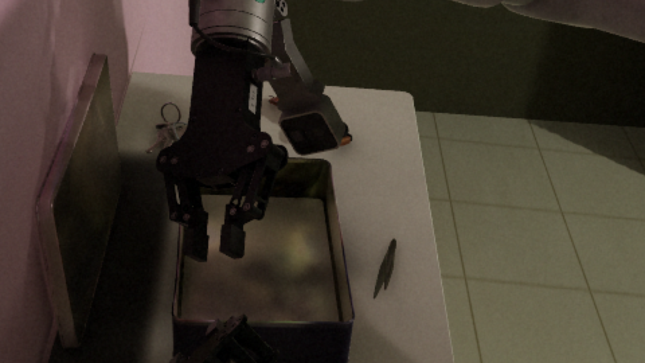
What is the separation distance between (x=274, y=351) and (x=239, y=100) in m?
0.228

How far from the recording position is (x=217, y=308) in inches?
28.28

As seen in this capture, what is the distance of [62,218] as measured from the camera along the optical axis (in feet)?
2.005

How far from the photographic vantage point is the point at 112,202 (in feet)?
2.608

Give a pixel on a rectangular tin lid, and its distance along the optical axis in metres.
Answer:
(70,217), 0.635 metres

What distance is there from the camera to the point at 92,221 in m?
0.709

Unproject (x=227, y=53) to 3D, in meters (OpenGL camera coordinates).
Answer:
(-0.066, 0.089, -0.605)

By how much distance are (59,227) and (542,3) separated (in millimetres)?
464

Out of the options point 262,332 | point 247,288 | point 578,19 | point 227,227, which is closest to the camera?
point 227,227

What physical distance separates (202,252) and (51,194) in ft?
0.367

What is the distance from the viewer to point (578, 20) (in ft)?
2.598

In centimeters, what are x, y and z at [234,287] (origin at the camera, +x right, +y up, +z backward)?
(-7.5, -9.0, -74.2)

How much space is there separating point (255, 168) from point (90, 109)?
8.06 inches

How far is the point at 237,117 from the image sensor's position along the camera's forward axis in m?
0.582

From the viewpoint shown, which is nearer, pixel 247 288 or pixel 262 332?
pixel 262 332

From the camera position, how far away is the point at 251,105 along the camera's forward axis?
0.595 metres

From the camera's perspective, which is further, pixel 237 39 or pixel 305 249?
pixel 305 249

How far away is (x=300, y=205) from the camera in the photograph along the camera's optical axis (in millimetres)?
847
